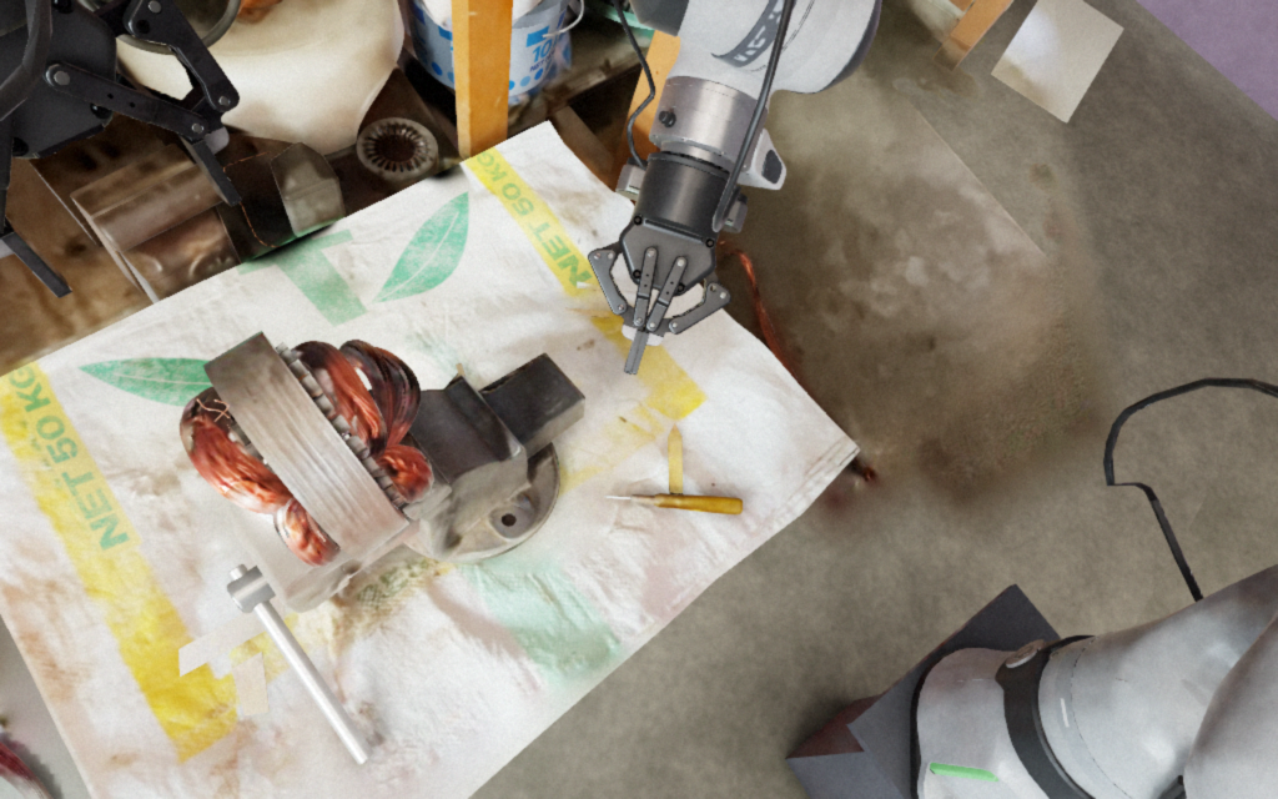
1. Range to the grey block at [310, 197]? Roughly is fine.
0.82 m
2. What's the actual width of the motor stator at [303, 456]? Roughly is fine.
0.13 m
3. Work out whether the beige insulation strip at [255, 699] or the yellow handled screwdriver at [684, 503] is the more distant one.
the yellow handled screwdriver
4. At what distance from the camera does the motor stator at [303, 456] appear? Roughly is fine.
0.39 m
